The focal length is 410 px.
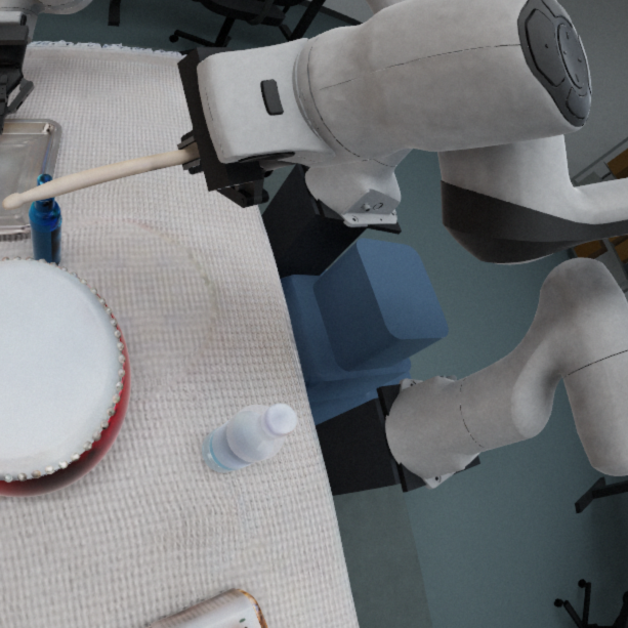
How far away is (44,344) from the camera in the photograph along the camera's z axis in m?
0.308

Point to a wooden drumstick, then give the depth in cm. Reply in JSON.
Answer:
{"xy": [140, 163], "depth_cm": 34.4}

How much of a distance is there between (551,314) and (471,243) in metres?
0.225

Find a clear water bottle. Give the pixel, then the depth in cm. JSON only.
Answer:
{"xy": [246, 447], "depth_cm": 36.9}

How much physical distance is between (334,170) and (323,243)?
0.178 metres

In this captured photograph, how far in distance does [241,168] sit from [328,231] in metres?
0.614

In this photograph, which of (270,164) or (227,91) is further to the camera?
(270,164)

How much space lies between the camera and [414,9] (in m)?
0.156

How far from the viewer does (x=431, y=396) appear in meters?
0.582

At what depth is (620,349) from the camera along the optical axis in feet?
1.167

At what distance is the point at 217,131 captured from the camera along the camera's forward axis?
0.206 m

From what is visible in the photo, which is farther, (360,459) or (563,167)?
(360,459)

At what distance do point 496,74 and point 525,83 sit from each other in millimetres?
12

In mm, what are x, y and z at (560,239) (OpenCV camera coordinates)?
(165, -55, 243)

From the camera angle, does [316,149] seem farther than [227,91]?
Yes

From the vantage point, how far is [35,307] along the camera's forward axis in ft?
1.042

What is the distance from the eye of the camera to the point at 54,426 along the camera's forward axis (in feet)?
0.926

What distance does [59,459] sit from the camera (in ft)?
0.915

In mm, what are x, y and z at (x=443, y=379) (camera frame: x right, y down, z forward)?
(197, 94, 604)
